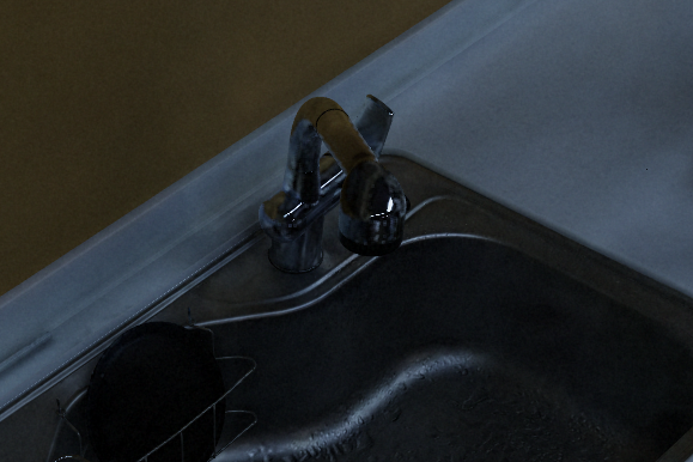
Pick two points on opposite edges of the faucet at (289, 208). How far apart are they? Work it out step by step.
Real size ~ 6.4 cm
Opposite edges: (264, 201), (324, 219)
Apparent size = sqrt((324 - 264)**2 + (219 - 201)**2) = 63 px
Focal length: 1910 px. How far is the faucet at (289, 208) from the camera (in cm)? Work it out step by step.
Distance from the camera = focal length * real size / apparent size = 1910 * 6.4 / 63 = 194.0 cm
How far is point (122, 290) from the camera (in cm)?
188.2
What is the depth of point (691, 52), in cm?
213.9
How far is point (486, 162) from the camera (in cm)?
200.5
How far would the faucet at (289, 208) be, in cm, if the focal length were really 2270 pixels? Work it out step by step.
Distance from the camera = focal length * real size / apparent size = 2270 * 6.4 / 63 = 230.6 cm
